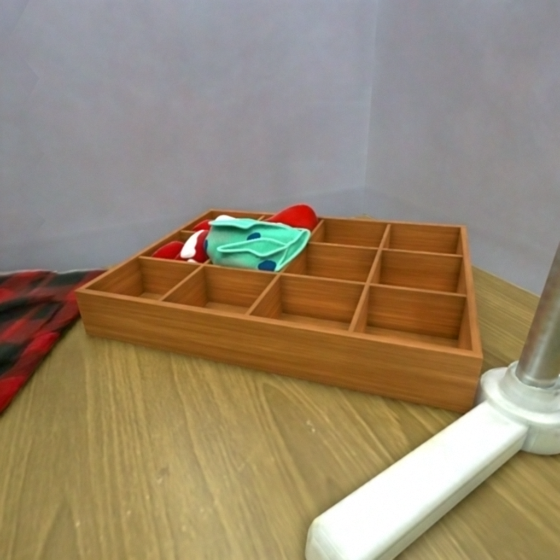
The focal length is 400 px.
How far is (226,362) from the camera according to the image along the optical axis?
33.9cm

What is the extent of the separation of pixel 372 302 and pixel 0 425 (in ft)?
1.018

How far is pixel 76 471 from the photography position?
25.3 centimetres

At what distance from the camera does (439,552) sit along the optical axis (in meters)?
0.201

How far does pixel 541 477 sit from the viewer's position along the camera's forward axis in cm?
23.4

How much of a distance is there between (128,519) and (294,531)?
9.4 cm

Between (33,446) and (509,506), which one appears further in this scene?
(33,446)

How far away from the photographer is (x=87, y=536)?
217 millimetres

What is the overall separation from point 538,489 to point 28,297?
500mm

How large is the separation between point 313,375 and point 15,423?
0.734 feet

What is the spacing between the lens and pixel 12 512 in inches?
9.09

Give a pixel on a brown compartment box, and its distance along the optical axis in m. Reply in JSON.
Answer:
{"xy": [340, 324], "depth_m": 0.380}

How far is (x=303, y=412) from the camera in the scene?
0.946 feet

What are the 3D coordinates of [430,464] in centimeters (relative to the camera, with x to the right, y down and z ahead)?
(8.3, 10.2, 21.9)

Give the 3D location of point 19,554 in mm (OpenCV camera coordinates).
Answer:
(-137, 145, 210)

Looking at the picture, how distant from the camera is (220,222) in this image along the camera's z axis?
1.330 feet

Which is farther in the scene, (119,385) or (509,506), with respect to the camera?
(119,385)

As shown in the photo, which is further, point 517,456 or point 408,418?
point 408,418
